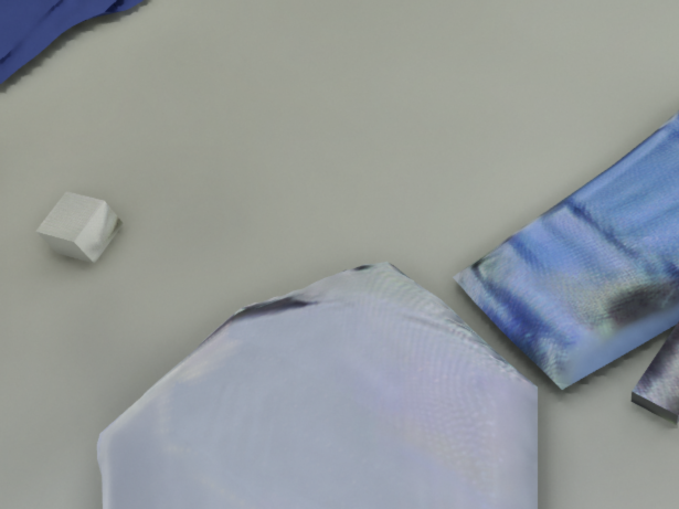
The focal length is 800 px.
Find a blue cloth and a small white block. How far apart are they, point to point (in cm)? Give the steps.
Blue cloth: pixel (537, 286), depth ≈ 36.4 cm
Small white block: pixel (87, 233), depth ≈ 43.5 cm
Offset across the image ≈ 23.8 cm
Depth offset = 43.5 − 36.4 = 7.1 cm
Distance = √(offset across the image² + depth offset²) = √(23.8² + 7.1²) = 24.8 cm
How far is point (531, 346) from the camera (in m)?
0.356
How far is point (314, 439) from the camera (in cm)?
31.4
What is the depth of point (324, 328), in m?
0.340
